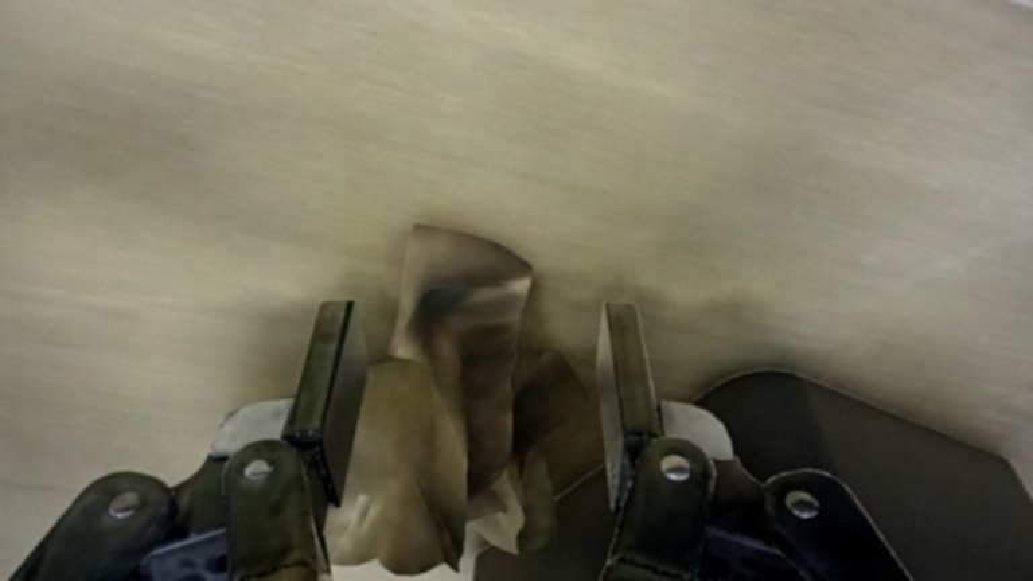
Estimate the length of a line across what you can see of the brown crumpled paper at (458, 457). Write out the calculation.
Physical size ≈ 7.0 cm
Opposite edges: (430, 570), (510, 250)
Size in the image = sqrt((510 - 430)^2 + (570 - 250)^2) = 330 px
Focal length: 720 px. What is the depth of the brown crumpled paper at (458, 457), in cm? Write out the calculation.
Depth = focal length * physical size / size in the image = 720 * 7.0 / 330 = 15.3 cm
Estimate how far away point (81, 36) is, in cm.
11.5
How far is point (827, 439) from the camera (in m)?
0.170
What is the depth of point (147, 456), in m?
0.219
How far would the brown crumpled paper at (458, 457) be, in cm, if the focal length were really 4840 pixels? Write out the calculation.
Depth = focal length * physical size / size in the image = 4840 * 7.0 / 330 = 102.7 cm
